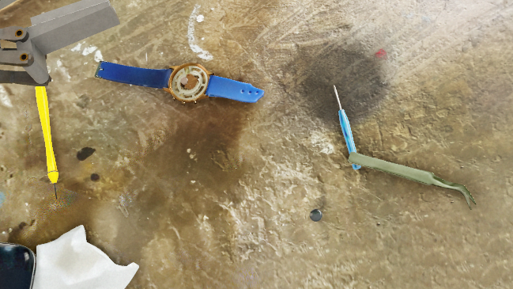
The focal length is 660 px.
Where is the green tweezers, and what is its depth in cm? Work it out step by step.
Position in the image: (376, 162)
Opposite edges: (350, 152), (474, 199)
Size in pixels = sqrt((474 - 350)**2 + (199 - 152)**2) = 133 px
True size ~ 10.7 cm
Depth = focal length * true size / size in pixels = 660 * 10.7 / 133 = 53.1 cm
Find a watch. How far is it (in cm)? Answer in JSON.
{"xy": [247, 96], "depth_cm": 59.8}
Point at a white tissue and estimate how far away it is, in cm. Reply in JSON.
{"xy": [82, 283], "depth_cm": 58.2}
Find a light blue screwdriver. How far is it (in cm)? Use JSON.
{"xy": [348, 134], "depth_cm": 56.9}
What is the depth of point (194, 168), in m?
0.597
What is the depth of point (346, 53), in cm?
59.6
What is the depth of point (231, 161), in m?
0.592
